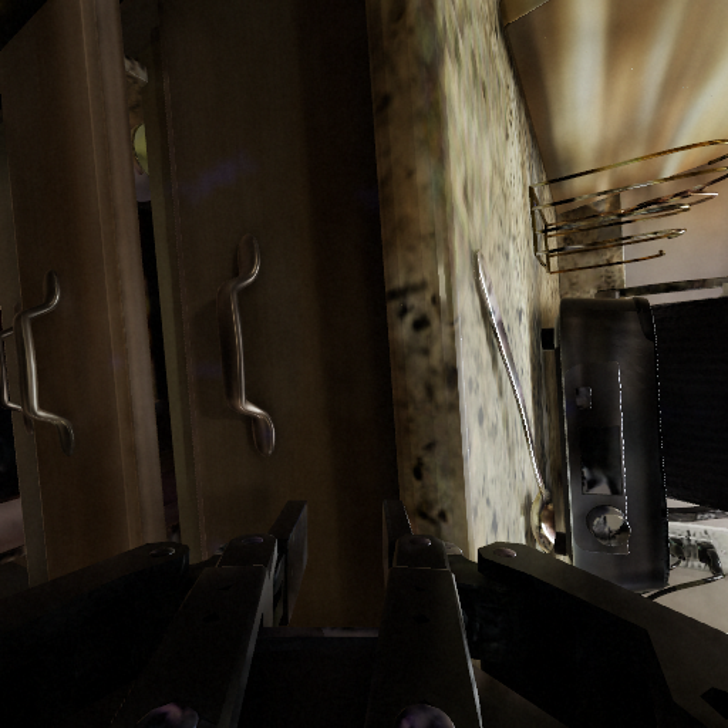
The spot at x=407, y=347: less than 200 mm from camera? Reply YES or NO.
YES
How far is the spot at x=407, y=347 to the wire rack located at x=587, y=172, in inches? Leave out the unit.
12.0
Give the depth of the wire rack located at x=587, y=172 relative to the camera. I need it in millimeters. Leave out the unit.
347
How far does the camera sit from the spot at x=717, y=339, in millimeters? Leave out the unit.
510
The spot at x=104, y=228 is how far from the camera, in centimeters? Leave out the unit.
24.1
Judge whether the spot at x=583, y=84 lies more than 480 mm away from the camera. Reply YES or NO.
NO
